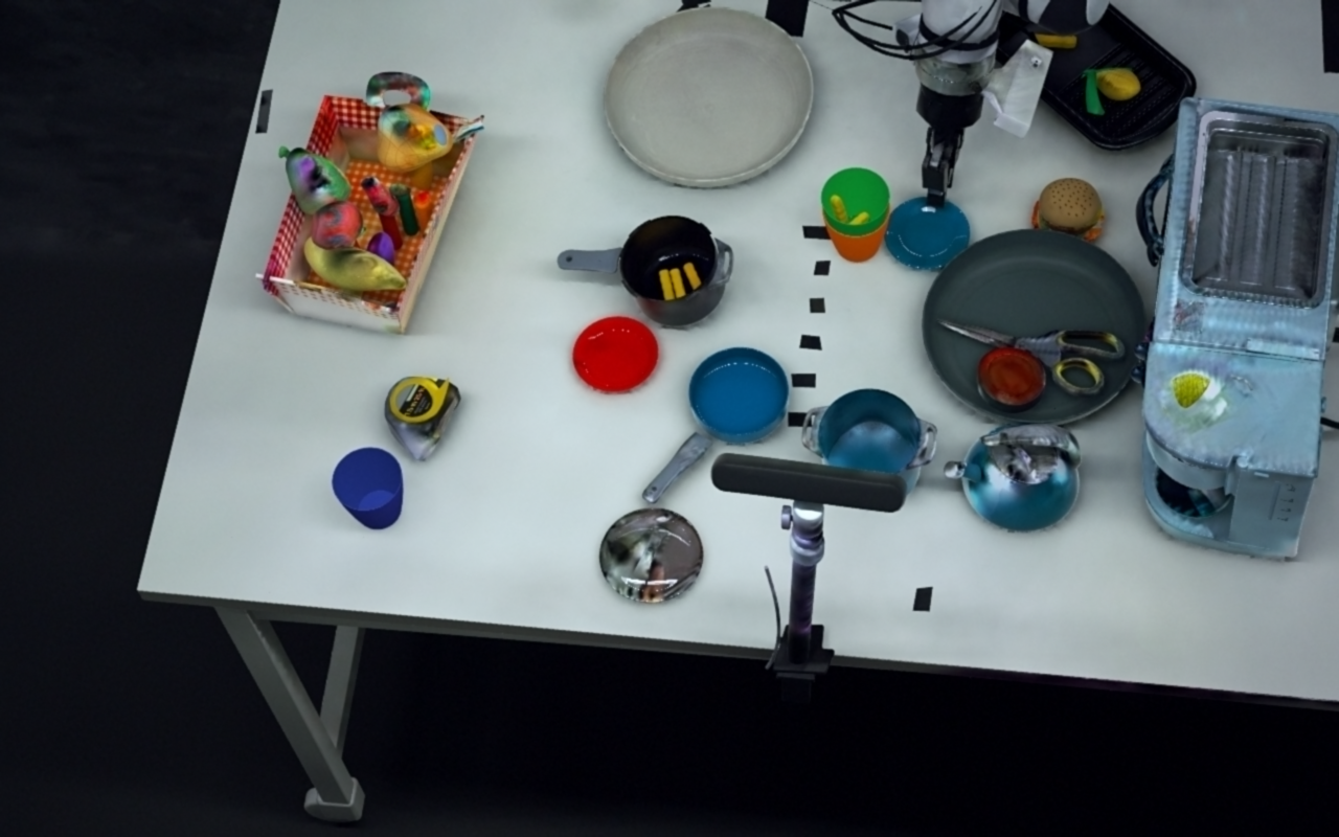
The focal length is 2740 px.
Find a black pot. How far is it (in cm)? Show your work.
Pixel: (642, 268)
Endpoints: (630, 293), (675, 215)
Span in pixels = sqrt((675 - 630)^2 + (293 - 215)^2) = 90 px
True span ≈ 10.8 cm
Distance = focal length * true span / span in pixels = 2740 * 10.8 / 90 = 328.8 cm
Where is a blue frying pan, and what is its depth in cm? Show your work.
Pixel: (758, 394)
Endpoints: (689, 395), (788, 395)
Span in pixels = 788 - 689 = 99 px
True span ≈ 11.2 cm
Distance = focal length * true span / span in pixels = 2740 * 11.2 / 99 = 310.0 cm
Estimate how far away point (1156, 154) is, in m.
3.214
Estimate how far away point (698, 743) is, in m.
3.733
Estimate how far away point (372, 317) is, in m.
3.131
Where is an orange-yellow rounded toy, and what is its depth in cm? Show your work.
Pixel: (402, 152)
Endpoints: (392, 105), (444, 154)
Span in pixels = sqrt((444 - 392)^2 + (154 - 105)^2) = 71 px
True span ≈ 8.2 cm
Distance = focal length * true span / span in pixels = 2740 * 8.2 / 71 = 316.5 cm
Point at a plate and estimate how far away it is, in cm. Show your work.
Pixel: (682, 65)
Endpoints: (603, 96), (812, 96)
Span in pixels = 812 - 603 = 209 px
True span ≈ 25.0 cm
Distance = focal length * true span / span in pixels = 2740 * 25.0 / 209 = 327.8 cm
